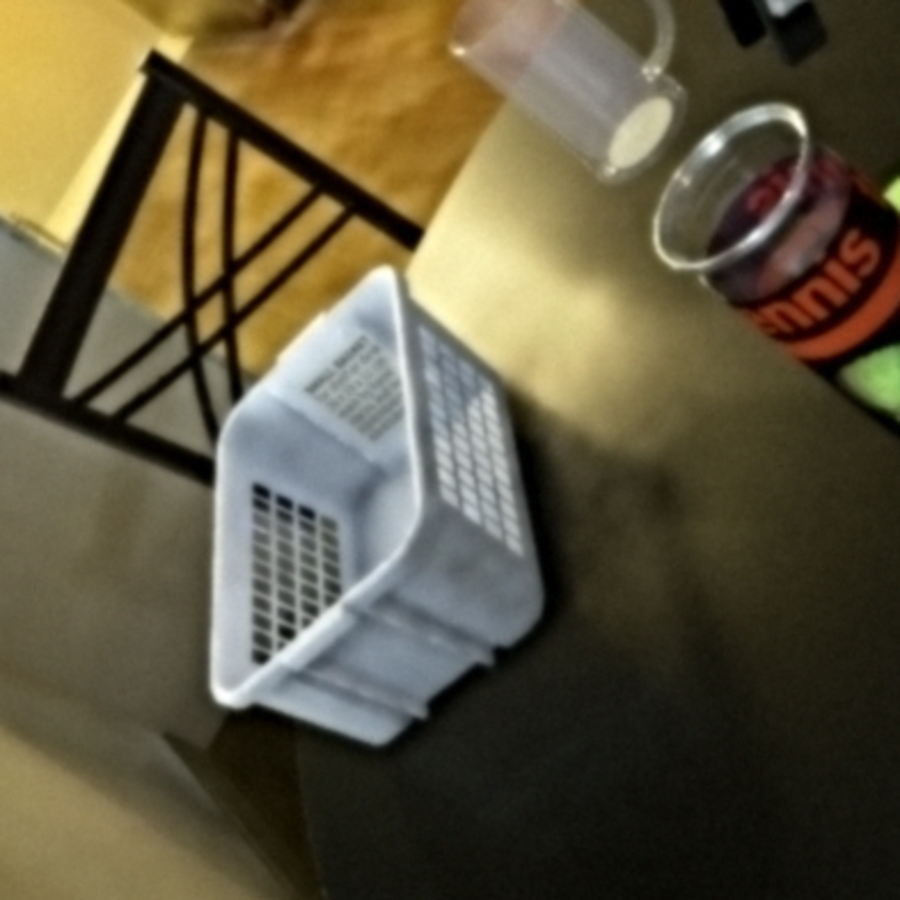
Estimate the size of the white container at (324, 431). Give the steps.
Physical size: about 31.8 cm
Opposite edges: (373, 743), (388, 265)
Apparent size = sqrt((388 - 373)^2 + (743 - 265)^2) = 478 px
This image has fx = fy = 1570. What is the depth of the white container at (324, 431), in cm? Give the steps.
Distance = focal length * physical size / apparent size = 1570 * 31.8 / 478 = 104.4 cm
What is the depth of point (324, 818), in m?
1.008
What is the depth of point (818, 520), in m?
0.798
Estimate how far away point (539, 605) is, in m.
0.929
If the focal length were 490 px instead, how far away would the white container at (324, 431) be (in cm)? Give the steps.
Distance = focal length * physical size / apparent size = 490 * 31.8 / 478 = 32.6 cm
